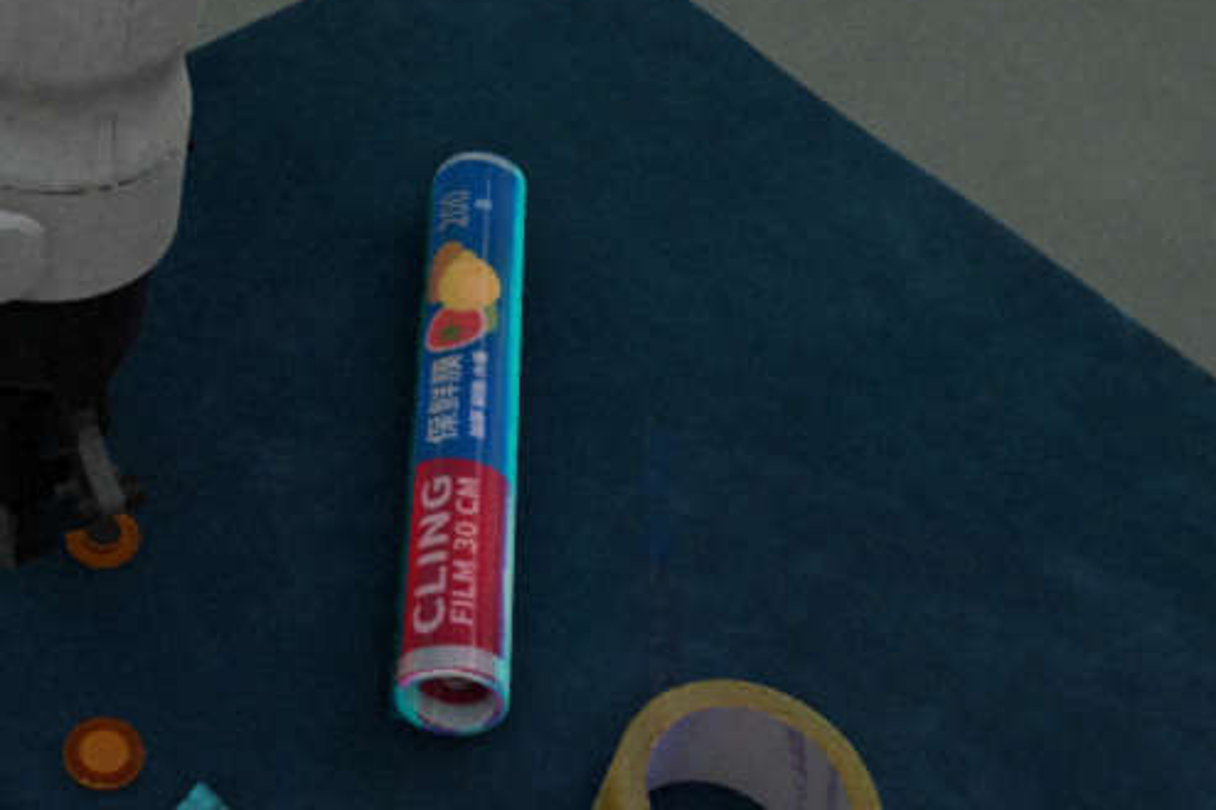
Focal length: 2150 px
- Across, is the orange button at column 94, row 759 bigger than 6.1 centimetres? Return JSON.
- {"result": false}
